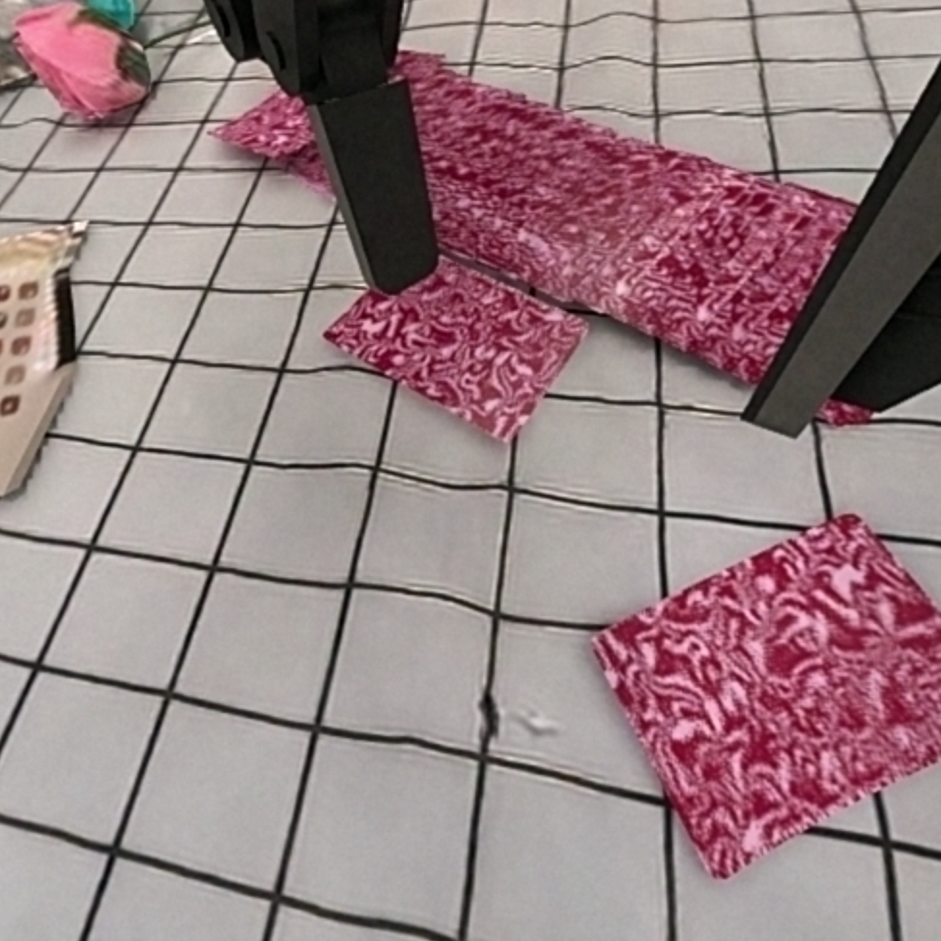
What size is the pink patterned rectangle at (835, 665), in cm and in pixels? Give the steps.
Actual size ≈ 8.7 cm
Opposite edges: (651, 761), (940, 612)
Size in pixels = √((940 − 651)² + (761 − 612)²) = 325 px
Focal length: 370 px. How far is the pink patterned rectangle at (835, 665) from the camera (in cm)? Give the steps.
Distance from the camera = focal length × actual size / size in pixels = 370 × 8.7 / 325 = 9.9 cm
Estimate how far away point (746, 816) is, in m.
0.089
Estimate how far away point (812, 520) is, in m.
0.110
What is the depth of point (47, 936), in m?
0.095
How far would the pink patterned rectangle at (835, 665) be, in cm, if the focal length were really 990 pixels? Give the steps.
Distance from the camera = focal length × actual size / size in pixels = 990 × 8.7 / 325 = 26.5 cm
